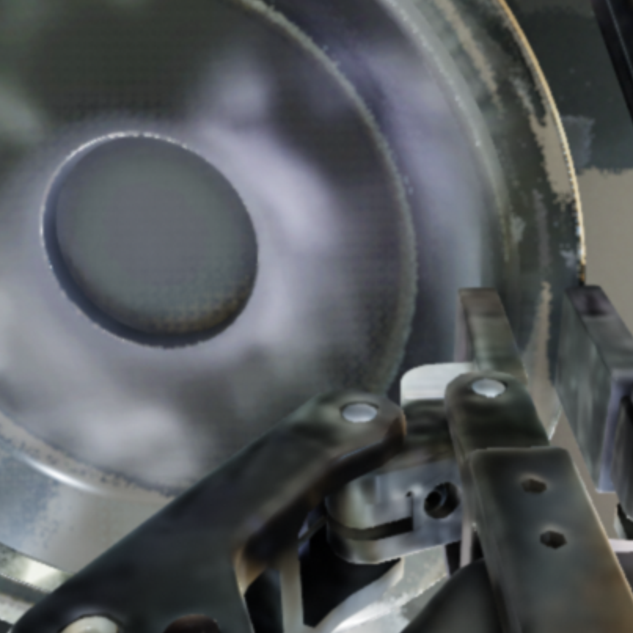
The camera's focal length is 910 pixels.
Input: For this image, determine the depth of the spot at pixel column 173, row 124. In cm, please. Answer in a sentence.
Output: Its depth is about 19.5 cm.
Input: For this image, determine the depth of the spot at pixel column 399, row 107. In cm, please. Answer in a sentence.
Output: Its depth is about 17.3 cm.
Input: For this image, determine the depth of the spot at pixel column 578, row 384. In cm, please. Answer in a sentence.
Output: Its depth is about 15.2 cm.
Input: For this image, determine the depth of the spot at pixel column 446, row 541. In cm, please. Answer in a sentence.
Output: Its depth is about 12.6 cm.
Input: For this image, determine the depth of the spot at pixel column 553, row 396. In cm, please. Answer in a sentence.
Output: Its depth is about 17.2 cm.
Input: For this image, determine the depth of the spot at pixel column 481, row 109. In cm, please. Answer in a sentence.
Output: Its depth is about 15.3 cm.
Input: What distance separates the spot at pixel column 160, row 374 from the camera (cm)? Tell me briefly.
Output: Close to 22.0 cm.
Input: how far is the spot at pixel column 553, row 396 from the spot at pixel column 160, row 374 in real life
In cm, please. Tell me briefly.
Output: About 9.6 cm, straight-line.
